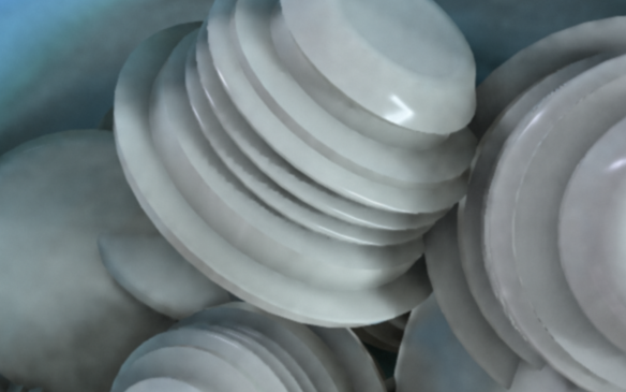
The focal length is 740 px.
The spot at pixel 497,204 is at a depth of 0.135m.
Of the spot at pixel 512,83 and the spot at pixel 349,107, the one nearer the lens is the spot at pixel 349,107.
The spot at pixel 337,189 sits 0.131m from the camera.
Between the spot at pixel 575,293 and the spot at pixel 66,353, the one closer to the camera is the spot at pixel 575,293.
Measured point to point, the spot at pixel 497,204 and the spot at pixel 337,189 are 0.029m apart.
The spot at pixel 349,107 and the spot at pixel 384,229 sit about 0.025m from each other.
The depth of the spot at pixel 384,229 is 0.142m.
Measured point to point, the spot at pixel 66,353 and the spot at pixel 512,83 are 0.145m apart.
